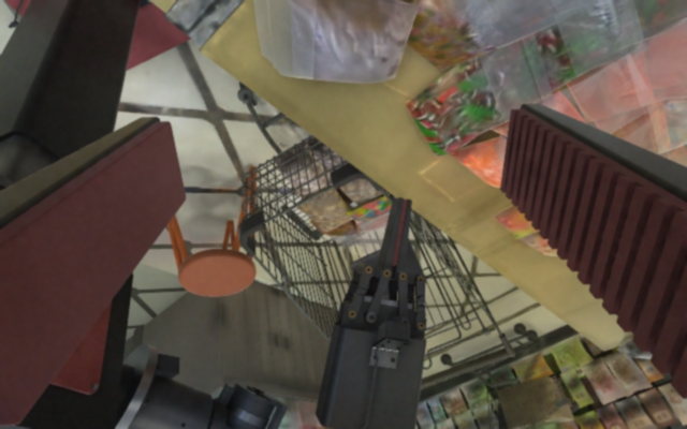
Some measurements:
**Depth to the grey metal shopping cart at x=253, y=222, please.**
101 centimetres

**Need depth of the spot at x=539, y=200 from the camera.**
9 centimetres

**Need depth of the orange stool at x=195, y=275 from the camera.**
155 centimetres

